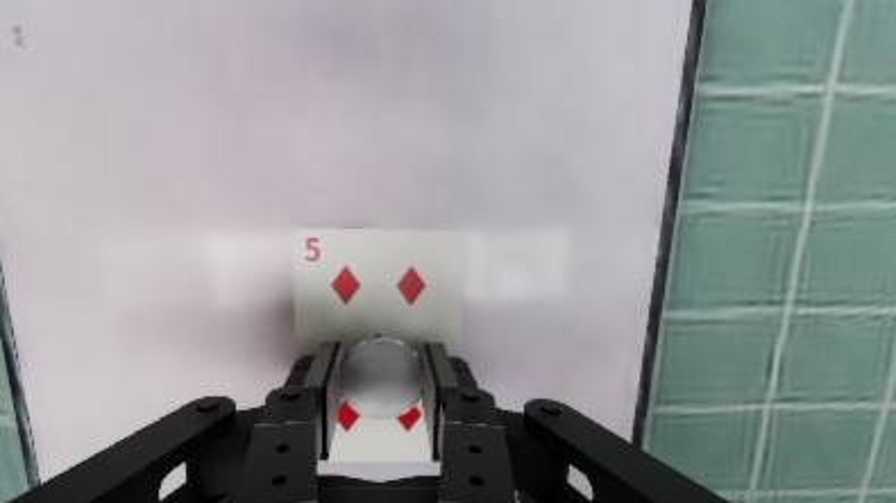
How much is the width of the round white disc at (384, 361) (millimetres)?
I'd put it at 28 mm.
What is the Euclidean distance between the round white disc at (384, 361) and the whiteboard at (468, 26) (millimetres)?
It comes to 108 mm.
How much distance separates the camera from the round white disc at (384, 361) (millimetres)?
It's roughly 148 mm from the lens.
